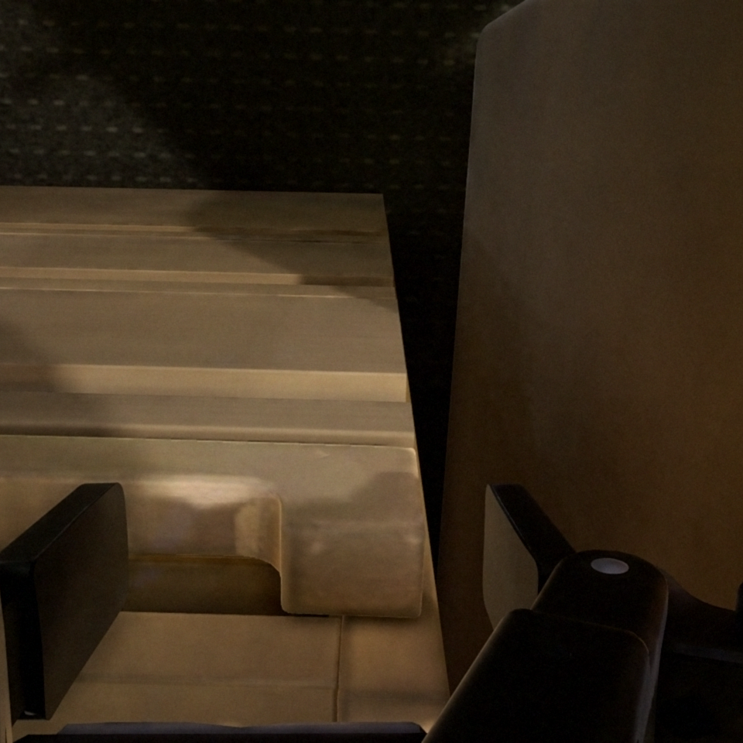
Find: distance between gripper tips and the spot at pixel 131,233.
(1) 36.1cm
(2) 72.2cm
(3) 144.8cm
(1) 36.1cm
